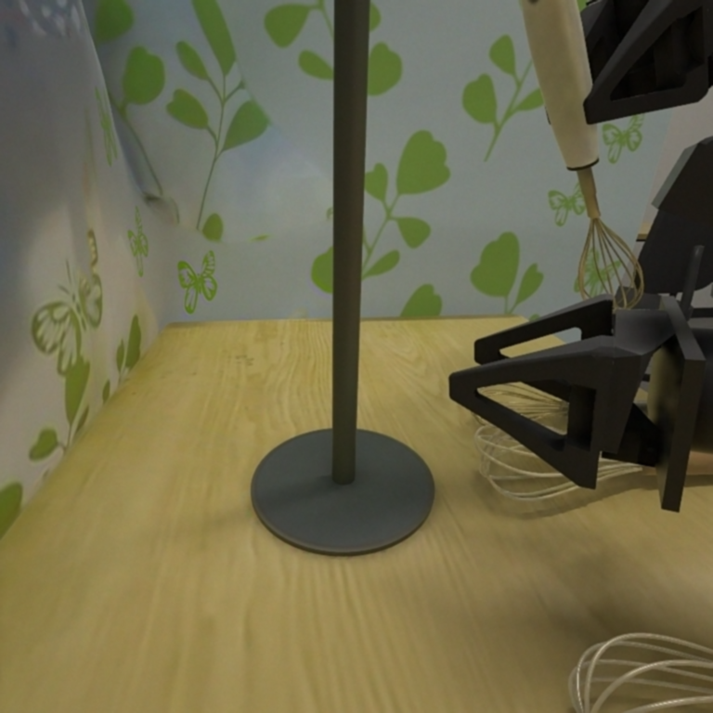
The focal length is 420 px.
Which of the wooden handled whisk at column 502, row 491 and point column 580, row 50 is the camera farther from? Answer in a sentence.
Given the wooden handled whisk at column 502, row 491 and point column 580, row 50, the farther one from the lens is the wooden handled whisk at column 502, row 491.
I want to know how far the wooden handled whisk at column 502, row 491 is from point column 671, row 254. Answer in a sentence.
Point column 671, row 254 lies at a distance from the wooden handled whisk at column 502, row 491 of about 172.6cm.
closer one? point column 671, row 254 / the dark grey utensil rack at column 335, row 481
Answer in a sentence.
In this photo, of point column 671, row 254 and the dark grey utensil rack at column 335, row 481, the one closer to the camera is the dark grey utensil rack at column 335, row 481.
